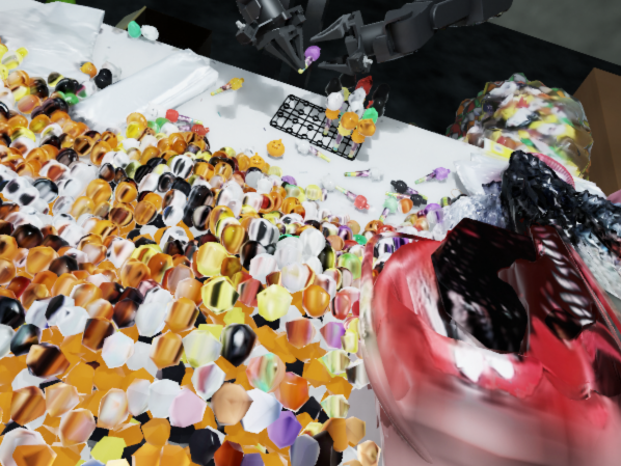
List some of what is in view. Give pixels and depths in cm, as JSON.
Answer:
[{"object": "pink-red bucket", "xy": [503, 453], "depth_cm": 66.3}]

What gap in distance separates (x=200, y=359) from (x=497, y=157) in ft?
2.997

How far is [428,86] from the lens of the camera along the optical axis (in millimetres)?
2715

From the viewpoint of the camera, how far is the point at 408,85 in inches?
105.62

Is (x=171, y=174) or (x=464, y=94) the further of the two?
(x=464, y=94)

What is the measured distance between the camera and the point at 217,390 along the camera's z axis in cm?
63.2

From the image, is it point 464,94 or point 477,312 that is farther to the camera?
point 464,94

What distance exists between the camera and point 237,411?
2.037 feet

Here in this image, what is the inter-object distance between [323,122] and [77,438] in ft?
2.809

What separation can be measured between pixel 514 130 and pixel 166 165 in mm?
980

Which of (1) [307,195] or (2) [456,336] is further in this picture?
(1) [307,195]

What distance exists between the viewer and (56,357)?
612 millimetres

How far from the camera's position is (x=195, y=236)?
898mm

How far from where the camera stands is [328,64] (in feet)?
3.531

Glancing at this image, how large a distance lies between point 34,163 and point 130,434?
53.7cm

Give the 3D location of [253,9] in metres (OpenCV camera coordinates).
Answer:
(-0.103, -0.407, 0.988)

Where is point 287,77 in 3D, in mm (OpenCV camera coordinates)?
(-108, -718, 2509)

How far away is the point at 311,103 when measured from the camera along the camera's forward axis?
126.5cm
